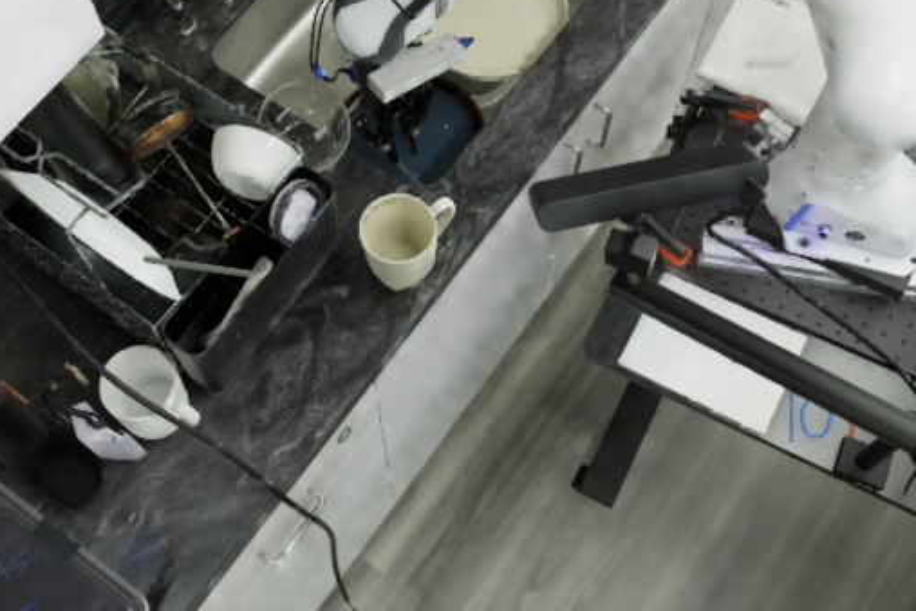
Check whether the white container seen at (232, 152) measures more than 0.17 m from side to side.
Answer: no
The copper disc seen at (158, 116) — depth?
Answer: ~1.37 m
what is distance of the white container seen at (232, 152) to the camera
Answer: ~1.35 m
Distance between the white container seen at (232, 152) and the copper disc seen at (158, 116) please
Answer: ~0.10 m
